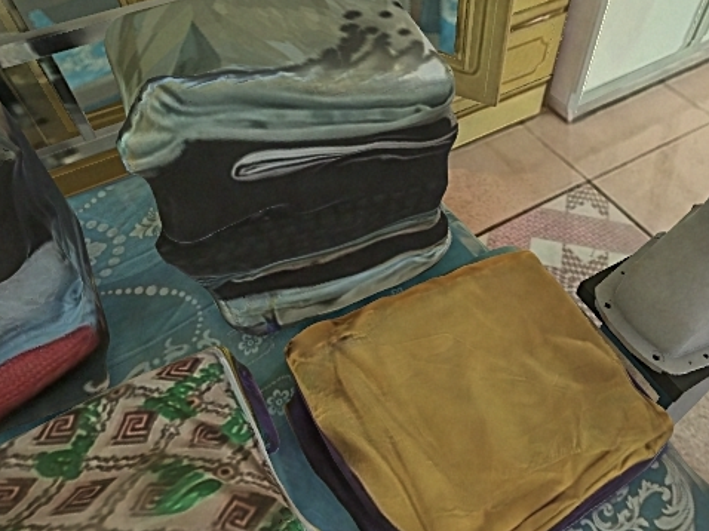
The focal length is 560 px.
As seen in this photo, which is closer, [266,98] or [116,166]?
[266,98]

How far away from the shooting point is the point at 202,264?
62.0cm

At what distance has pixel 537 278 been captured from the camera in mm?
657

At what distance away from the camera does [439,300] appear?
0.653 m

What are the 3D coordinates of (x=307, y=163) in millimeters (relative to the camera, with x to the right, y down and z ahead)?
(-46, -104, 569)

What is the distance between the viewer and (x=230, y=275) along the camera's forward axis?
65.9 centimetres

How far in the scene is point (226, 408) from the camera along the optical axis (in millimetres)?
556

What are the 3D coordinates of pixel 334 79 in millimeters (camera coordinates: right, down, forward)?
(-18, -178, 528)

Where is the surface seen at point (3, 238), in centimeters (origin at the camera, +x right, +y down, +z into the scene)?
(-32.2, -2.7, 55.0)

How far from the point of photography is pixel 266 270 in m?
0.678

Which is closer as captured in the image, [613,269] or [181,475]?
[181,475]

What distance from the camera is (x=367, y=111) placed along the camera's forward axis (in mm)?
547

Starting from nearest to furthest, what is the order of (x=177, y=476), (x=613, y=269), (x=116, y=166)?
(x=177, y=476) → (x=613, y=269) → (x=116, y=166)

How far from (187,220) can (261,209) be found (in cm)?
7.0

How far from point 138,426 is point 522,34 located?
47.72 inches

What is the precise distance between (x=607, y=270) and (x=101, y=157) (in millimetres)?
873

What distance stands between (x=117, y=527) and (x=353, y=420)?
0.721ft

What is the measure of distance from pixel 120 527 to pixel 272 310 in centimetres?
28.6

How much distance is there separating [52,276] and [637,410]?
617 mm

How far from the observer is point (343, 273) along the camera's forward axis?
0.689 metres

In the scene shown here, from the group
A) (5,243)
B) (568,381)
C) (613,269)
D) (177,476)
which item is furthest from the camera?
(613,269)

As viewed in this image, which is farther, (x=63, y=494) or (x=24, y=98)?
(x=24, y=98)

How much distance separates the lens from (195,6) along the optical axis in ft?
1.980
